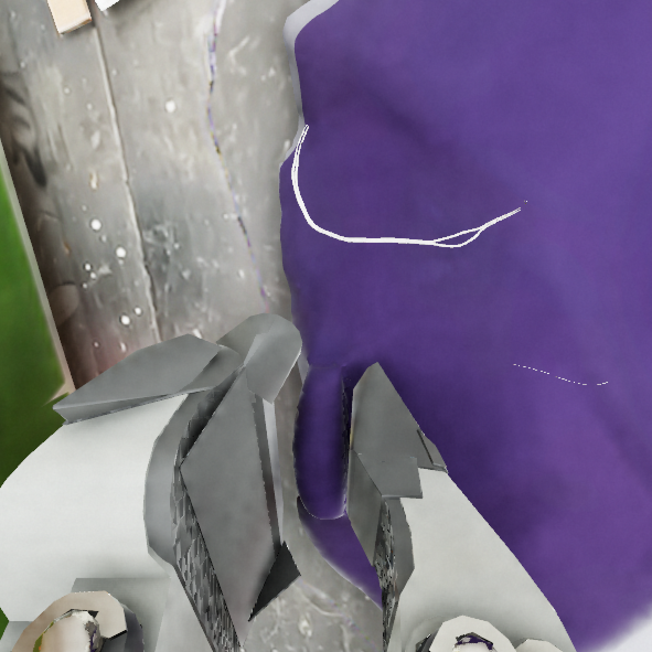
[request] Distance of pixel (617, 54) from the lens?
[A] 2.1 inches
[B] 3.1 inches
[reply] B
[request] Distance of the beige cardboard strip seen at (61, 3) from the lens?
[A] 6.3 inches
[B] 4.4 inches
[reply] B
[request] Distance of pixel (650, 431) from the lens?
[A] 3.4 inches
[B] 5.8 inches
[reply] A
